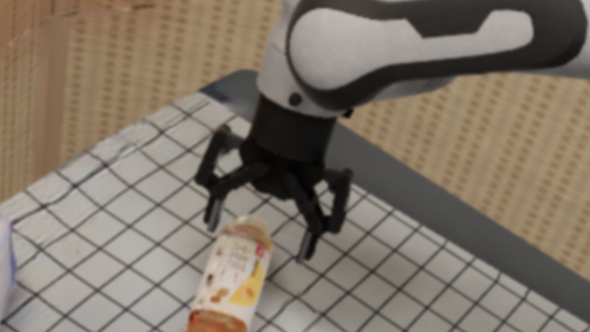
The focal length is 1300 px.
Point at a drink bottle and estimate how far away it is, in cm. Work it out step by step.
Location: (212, 303)
Edge pixels: (200, 282), (258, 300)
Size in pixels = sqrt((258 - 200)^2 + (300 - 282)^2) = 61 px
Physical size ≈ 6.0 cm
Depth = focal length * physical size / size in pixels = 1300 * 6.0 / 61 = 127.9 cm
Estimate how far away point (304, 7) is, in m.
1.030
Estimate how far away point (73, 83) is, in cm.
199.2
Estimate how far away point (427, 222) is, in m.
1.537
